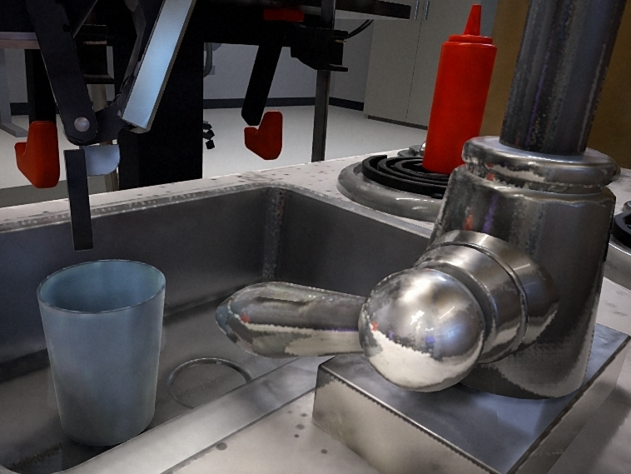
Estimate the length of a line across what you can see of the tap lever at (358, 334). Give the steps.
True span ≈ 6.3 cm
Endpoints: (255, 355), (520, 302)
Apparent span = sqrt((520 - 255)^2 + (355 - 302)^2) = 270 px
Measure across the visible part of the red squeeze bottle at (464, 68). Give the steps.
True span ≈ 10.6 cm
Endpoints: (443, 174), (478, 5)
Apparent span = sqrt((478 - 443)^2 + (174 - 5)^2) = 173 px
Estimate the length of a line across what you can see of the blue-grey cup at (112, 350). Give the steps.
True span ≈ 4.2 cm
Endpoints: (49, 362), (160, 341)
Apparent span = sqrt((160 - 49)^2 + (362 - 341)^2) = 113 px
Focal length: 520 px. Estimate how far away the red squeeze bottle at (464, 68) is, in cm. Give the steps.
Depth = focal length * true span / apparent span = 520 * 10.6 / 173 = 31.9 cm
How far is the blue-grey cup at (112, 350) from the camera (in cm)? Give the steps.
Depth = focal length * true span / apparent span = 520 * 4.2 / 113 = 19.3 cm
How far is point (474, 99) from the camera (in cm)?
33.4
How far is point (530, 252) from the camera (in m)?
0.12
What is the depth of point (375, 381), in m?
0.13
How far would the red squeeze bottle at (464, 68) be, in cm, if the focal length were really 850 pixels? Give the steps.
Depth = focal length * true span / apparent span = 850 * 10.6 / 173 = 52.1 cm
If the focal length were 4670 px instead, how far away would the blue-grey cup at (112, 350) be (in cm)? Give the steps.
Depth = focal length * true span / apparent span = 4670 * 4.2 / 113 = 173.6 cm
